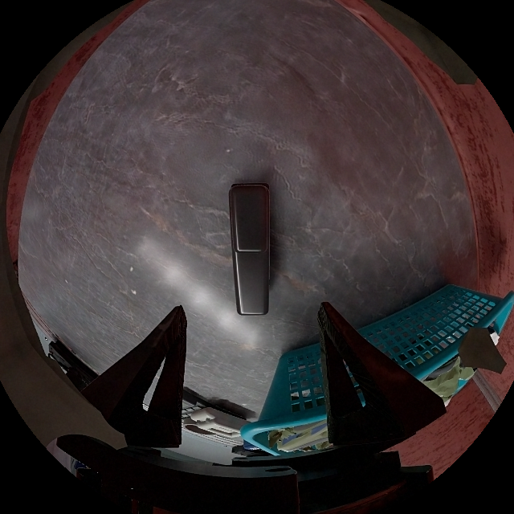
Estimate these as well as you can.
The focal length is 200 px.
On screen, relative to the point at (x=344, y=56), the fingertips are lower.
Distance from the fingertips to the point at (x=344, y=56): 22.6 cm.
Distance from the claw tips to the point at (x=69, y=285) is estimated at 27.8 cm.
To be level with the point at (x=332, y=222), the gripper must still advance 8.0 cm.
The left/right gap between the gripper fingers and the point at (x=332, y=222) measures 7.0 cm to the right.
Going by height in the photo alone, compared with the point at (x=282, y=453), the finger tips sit higher.
